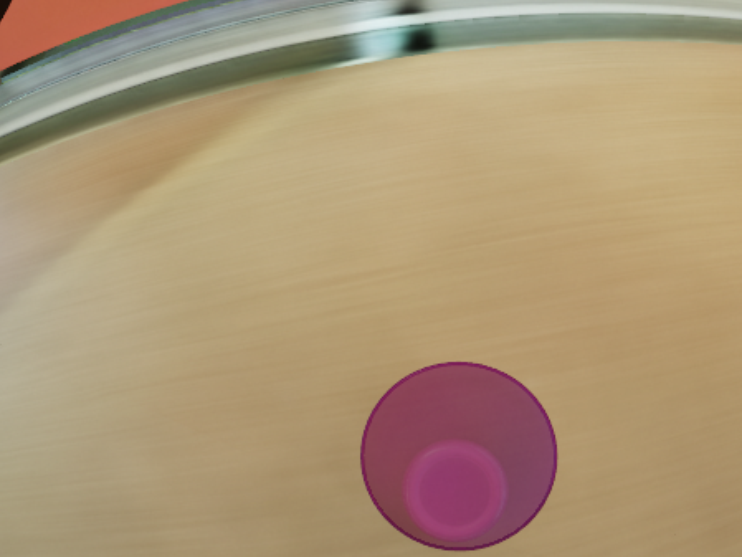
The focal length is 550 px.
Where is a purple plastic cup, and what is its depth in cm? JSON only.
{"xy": [443, 425], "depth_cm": 27.3}
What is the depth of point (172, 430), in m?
0.30
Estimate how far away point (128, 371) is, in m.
0.31
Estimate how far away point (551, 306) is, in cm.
33.3
